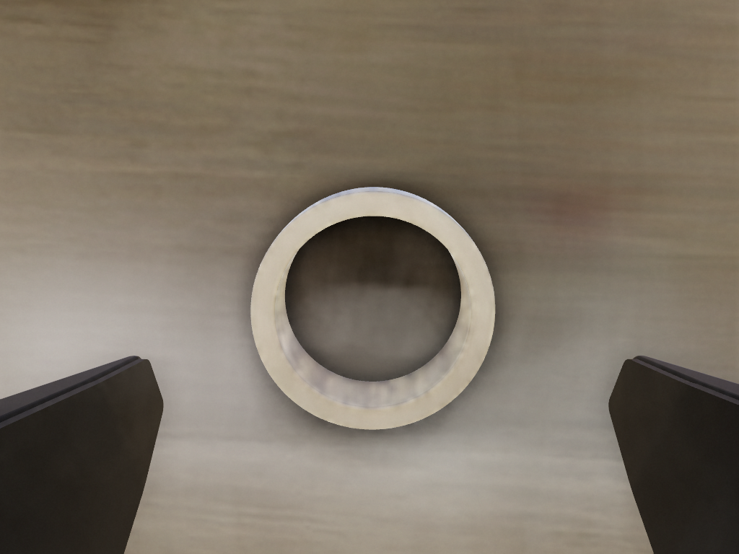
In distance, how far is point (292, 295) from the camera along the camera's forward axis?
134 mm

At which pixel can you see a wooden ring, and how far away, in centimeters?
[337,408], 12.2 centimeters

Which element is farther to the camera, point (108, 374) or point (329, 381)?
point (329, 381)

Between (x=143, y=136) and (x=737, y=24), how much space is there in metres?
0.106

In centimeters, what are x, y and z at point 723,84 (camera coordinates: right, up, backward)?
(6.3, 3.4, -12.8)

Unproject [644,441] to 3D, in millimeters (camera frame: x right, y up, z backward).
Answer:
(36, -22, -95)

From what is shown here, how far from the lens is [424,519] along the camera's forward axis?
0.466 feet

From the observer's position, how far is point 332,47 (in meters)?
0.127

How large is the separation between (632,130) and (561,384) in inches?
1.90

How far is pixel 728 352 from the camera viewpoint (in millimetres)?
136

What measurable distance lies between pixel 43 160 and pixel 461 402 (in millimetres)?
89

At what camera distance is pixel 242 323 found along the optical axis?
0.444 ft

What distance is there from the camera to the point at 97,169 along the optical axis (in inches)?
5.14

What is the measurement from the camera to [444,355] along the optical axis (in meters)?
0.131

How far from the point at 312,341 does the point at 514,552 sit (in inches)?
2.30

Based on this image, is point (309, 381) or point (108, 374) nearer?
point (108, 374)

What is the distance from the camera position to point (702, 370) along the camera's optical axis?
0.137m
